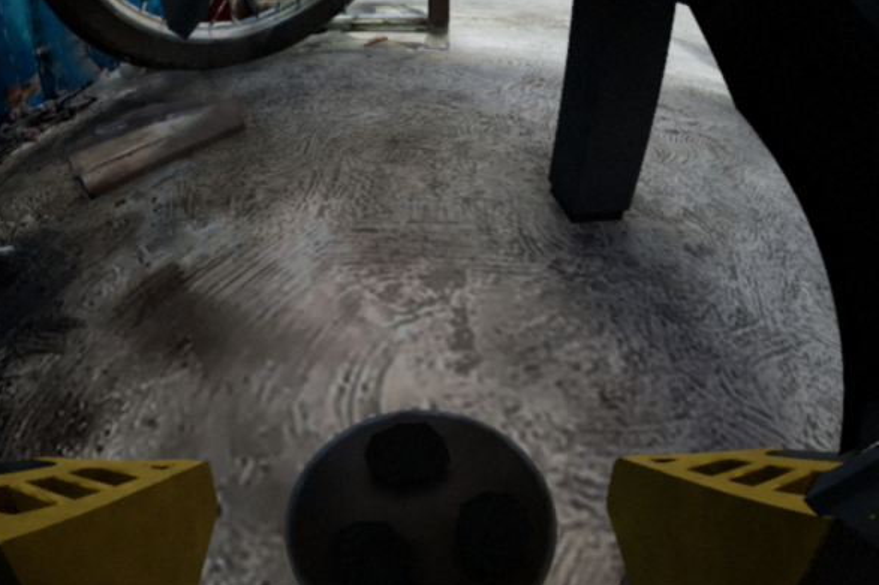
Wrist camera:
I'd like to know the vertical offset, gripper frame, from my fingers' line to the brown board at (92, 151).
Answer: Up by 0.108 metres.
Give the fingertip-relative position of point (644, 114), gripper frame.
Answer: Right by 0.135 metres, up by 0.109 metres, forward by 0.149 metres.
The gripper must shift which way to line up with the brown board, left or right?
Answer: Left.
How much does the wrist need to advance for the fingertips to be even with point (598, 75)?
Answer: 0.137 metres.
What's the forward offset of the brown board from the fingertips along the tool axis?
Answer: 0.279 metres.
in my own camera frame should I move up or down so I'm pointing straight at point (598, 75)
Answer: Up.
